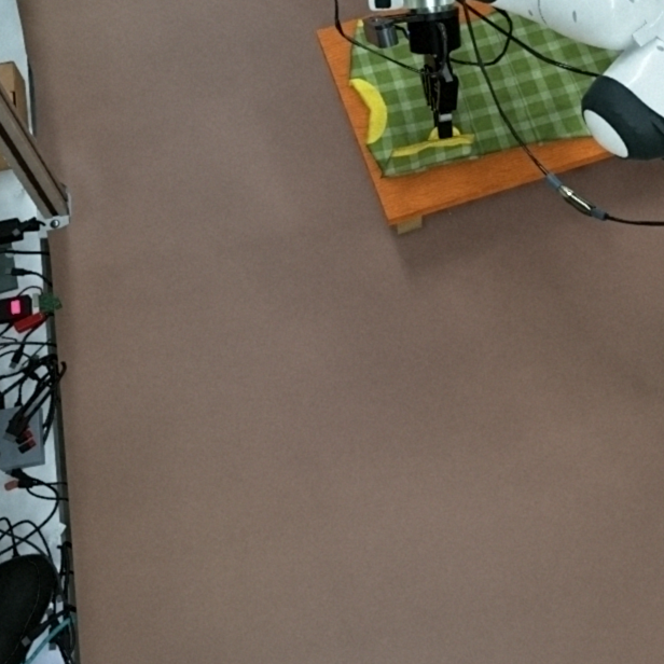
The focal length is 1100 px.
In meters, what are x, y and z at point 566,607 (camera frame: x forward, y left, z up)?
(1.486, -0.312, -0.365)

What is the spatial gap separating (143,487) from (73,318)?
290mm

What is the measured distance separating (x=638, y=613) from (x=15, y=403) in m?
0.925

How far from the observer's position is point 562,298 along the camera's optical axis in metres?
1.648

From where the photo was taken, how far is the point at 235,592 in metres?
1.525

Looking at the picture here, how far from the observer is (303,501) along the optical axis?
1563 mm

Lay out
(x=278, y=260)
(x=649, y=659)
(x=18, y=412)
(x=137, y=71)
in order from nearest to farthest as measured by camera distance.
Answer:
1. (x=649, y=659)
2. (x=18, y=412)
3. (x=278, y=260)
4. (x=137, y=71)

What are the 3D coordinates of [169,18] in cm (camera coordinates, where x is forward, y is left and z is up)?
(188.8, 28.1, 54.2)

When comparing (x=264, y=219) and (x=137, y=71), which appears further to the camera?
(x=137, y=71)

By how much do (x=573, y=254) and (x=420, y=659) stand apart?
632 millimetres

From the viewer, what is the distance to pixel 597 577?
1.497 metres

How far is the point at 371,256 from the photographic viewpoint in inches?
66.74

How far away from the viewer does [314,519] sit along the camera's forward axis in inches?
61.16

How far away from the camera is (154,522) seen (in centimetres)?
156.8

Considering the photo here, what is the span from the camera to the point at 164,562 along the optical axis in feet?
5.074

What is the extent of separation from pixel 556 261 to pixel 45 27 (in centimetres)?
96.6
